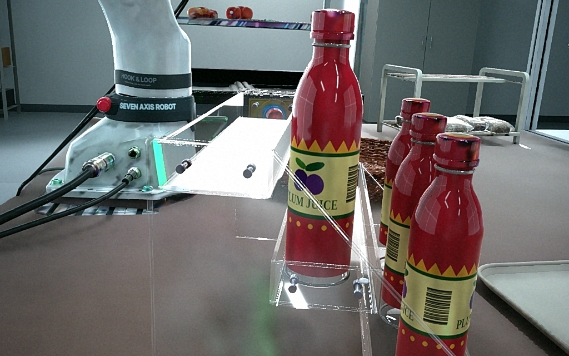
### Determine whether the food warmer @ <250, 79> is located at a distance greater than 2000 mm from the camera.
no

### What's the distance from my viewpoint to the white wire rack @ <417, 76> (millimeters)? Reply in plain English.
The white wire rack @ <417, 76> sits about 1223 mm away.

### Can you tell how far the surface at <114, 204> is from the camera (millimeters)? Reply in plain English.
Roughly 744 mm.

